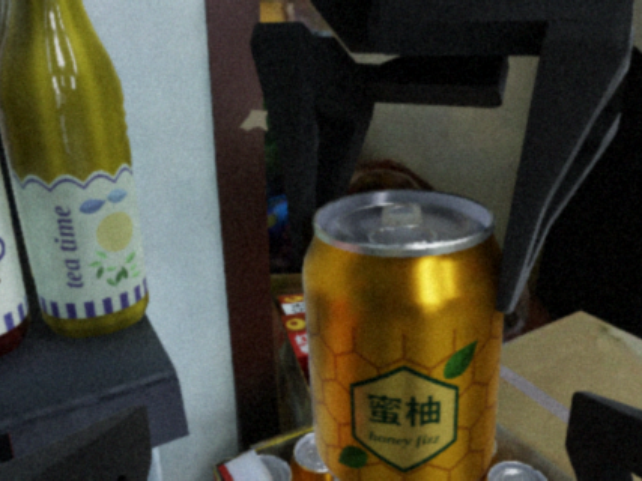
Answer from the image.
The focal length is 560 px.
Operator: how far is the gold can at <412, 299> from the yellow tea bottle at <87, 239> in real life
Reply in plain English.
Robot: About 20.1 centimeters, straight-line.
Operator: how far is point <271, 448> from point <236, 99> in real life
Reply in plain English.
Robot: About 36.9 centimeters, straight-line.
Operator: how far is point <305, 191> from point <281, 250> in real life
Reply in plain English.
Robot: About 110.7 centimeters, straight-line.
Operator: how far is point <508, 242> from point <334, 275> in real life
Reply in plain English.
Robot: About 5.0 centimeters, straight-line.
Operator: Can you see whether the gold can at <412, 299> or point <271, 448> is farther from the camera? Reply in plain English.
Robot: The more distant is point <271, 448>.
